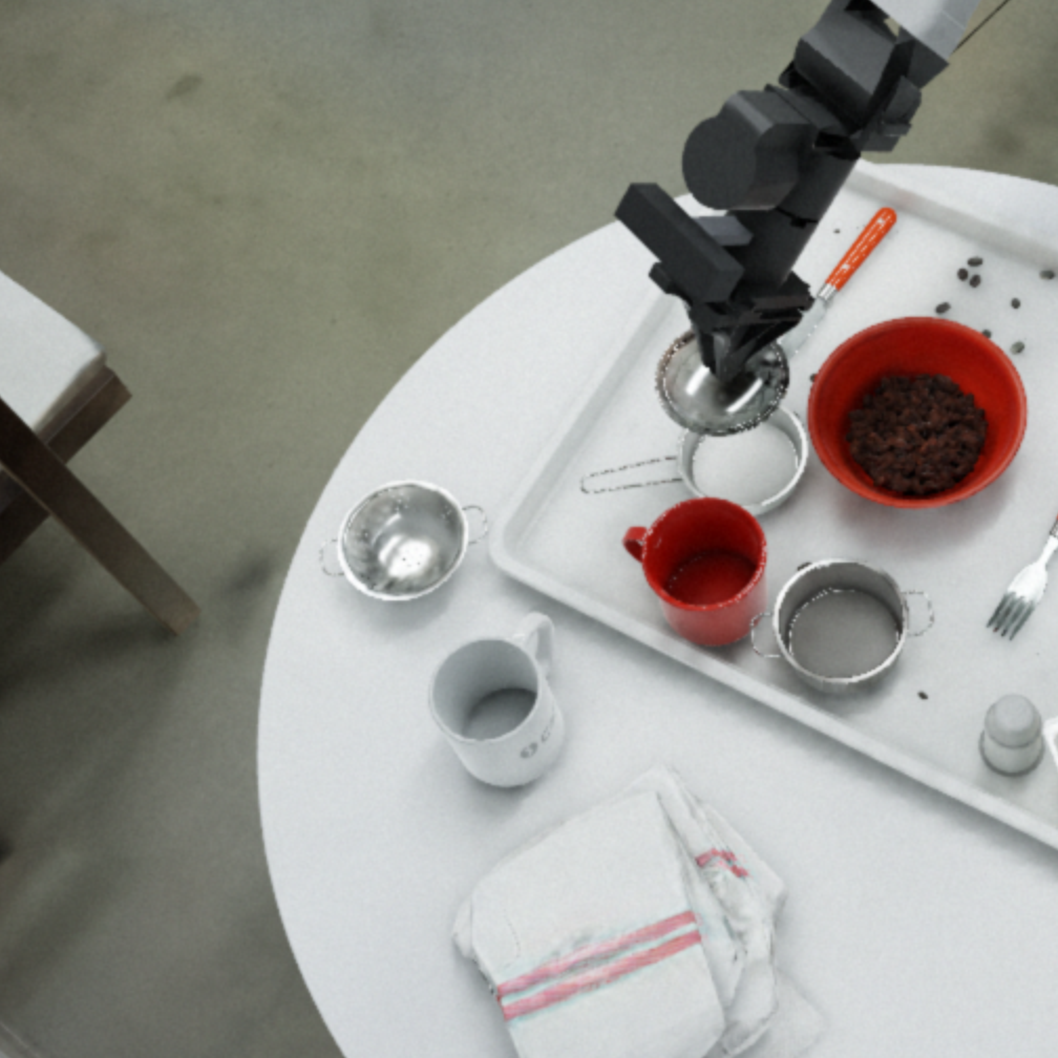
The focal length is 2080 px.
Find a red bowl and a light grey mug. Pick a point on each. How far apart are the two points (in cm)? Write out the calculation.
Red bowl: pixel (905, 341), depth ≈ 159.8 cm
Light grey mug: pixel (485, 702), depth ≈ 154.7 cm
Offset across the image ≈ 41.9 cm
Depth offset = 159.8 - 154.7 = 5.1 cm
Total distance = √(offset across the image² + depth offset²) = √(41.9² + 5.1²) = 42.2 cm
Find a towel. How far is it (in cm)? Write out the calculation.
Position in the image: (637, 975)
Opposite edges: (506, 1025), (730, 922)
Size in the image = √((730 - 506)² + (1025 - 922)²) = 247 px
Real size ≈ 16.4 cm
Depth = focal length · real size / size in the image = 2080 · 16.4 / 247 = 138.1 cm
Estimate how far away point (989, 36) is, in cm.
266.2
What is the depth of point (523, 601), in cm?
158.8
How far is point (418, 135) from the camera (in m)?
2.706
